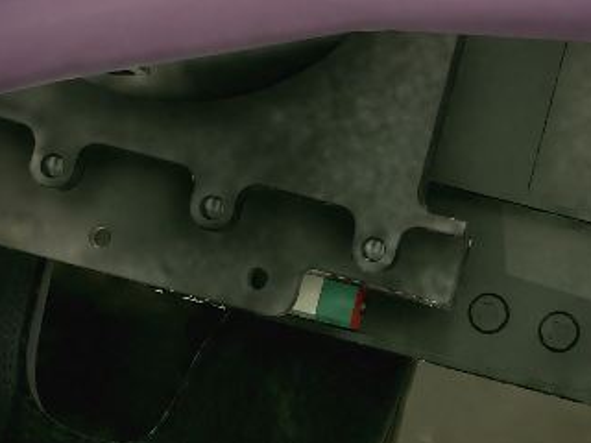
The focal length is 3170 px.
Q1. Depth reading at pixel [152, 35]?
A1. 18.1 centimeters

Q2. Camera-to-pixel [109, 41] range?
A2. 18.1 centimeters

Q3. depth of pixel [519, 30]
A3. 18.9 centimeters

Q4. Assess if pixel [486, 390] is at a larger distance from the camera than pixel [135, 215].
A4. yes

